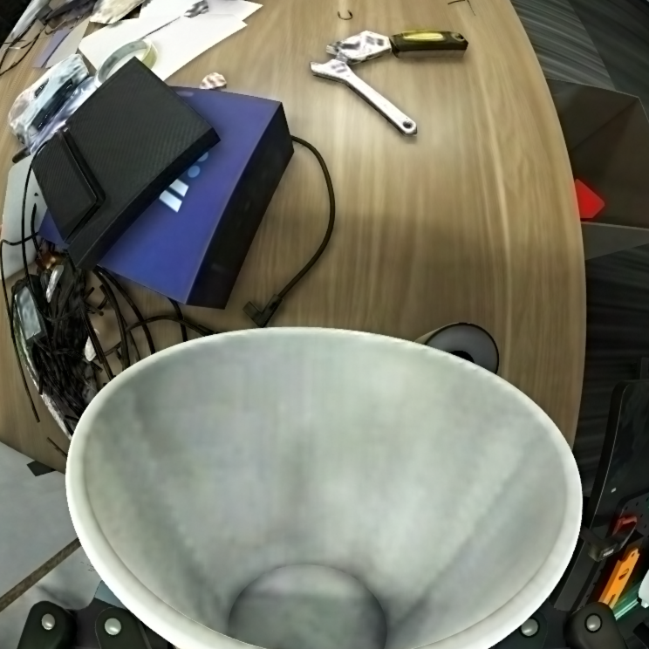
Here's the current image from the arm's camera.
front-most of the white cup seen at (270, 538), the black flat case seen at (135, 110): the white cup
the blue box seen at (215, 225) vs pixel (297, 566) closest: pixel (297, 566)
estimated 3D distance, the tangled black cables seen at (66, 333) to pixel (79, 193): 17.3cm
the wrench seen at (436, 41) range from camera: 27.4cm
the black cable seen at (262, 319) farther than pixel (257, 379) by: 19.0cm
the tangled black cables seen at (66, 333) camera range: 28.7cm
pixel (448, 577) distance to camera: 6.4cm
range to pixel (261, 145): 21.7cm
